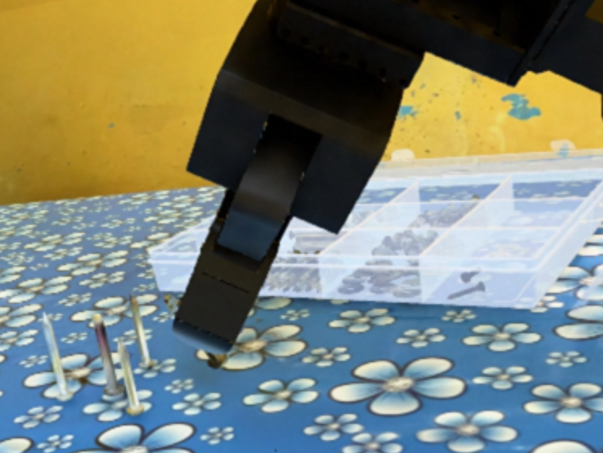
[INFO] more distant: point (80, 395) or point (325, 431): point (80, 395)
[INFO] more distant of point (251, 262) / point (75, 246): point (75, 246)
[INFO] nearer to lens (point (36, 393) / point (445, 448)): point (445, 448)
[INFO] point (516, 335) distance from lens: 0.428 m
